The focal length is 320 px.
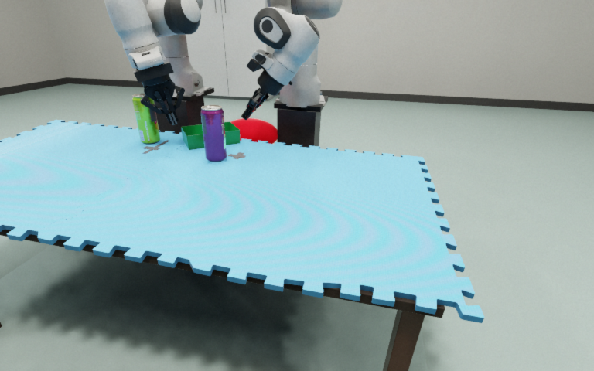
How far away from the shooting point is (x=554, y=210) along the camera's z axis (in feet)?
4.703

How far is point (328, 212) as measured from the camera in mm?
651

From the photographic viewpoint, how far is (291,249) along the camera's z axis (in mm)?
540

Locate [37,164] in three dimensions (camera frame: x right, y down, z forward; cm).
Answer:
(-67.6, -5.5, 82.2)

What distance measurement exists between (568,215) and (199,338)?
1.590m

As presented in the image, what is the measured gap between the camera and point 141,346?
80.5cm

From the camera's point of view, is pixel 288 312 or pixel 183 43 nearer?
pixel 288 312

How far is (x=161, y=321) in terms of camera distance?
0.875 m

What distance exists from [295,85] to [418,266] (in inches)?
30.73

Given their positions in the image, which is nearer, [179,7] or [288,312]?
[179,7]

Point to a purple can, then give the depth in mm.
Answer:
[216,151], 850 mm

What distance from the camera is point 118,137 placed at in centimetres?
103.1

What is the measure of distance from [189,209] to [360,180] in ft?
1.354

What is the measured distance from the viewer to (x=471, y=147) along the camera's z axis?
2193mm

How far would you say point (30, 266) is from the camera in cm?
106.7

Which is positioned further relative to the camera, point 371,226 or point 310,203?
point 310,203

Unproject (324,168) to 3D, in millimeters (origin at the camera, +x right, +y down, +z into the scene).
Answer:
(74, -47, 855)

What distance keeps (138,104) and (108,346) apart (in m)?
0.657
